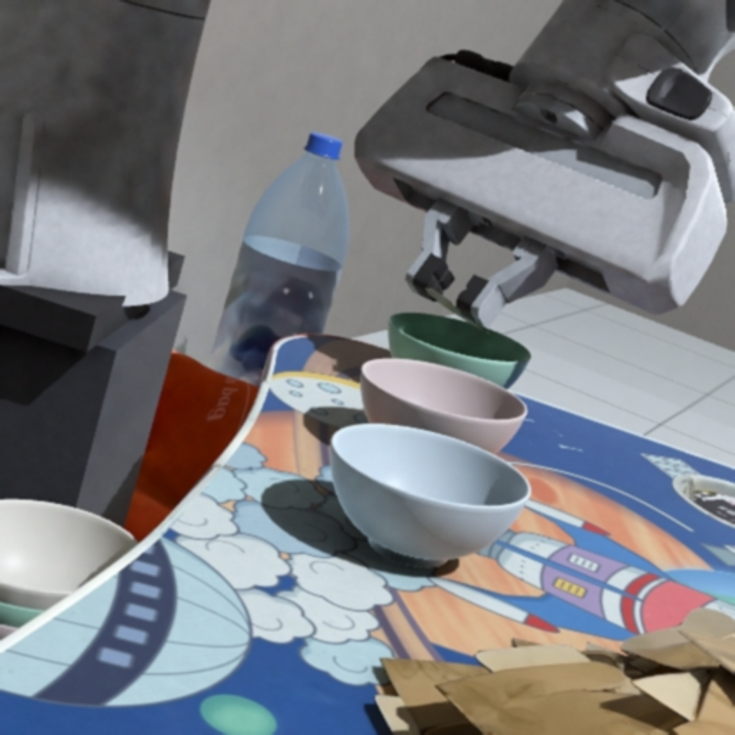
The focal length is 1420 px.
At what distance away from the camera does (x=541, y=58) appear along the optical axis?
70.8cm

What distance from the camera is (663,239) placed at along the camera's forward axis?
65.8 centimetres

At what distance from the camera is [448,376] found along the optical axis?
0.656 m

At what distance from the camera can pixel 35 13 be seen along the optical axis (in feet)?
2.101

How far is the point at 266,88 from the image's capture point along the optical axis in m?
1.443

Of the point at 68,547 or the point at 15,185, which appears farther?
the point at 15,185

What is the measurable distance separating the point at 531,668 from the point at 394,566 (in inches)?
5.04

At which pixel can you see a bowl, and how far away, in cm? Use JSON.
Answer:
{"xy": [421, 477], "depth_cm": 55.0}

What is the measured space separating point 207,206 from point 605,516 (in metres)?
0.868

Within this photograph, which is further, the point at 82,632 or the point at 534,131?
the point at 534,131

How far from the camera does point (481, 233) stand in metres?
0.736

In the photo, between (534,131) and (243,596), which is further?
(534,131)

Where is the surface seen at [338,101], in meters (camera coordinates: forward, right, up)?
(1.596, -0.033, 0.300)

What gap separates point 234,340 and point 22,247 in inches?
24.33

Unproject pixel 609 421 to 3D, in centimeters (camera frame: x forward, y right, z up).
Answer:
(188.0, 32.1, -7.1)

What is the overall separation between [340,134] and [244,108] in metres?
0.233

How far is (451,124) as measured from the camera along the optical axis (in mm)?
741

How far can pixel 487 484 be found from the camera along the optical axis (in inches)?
21.32
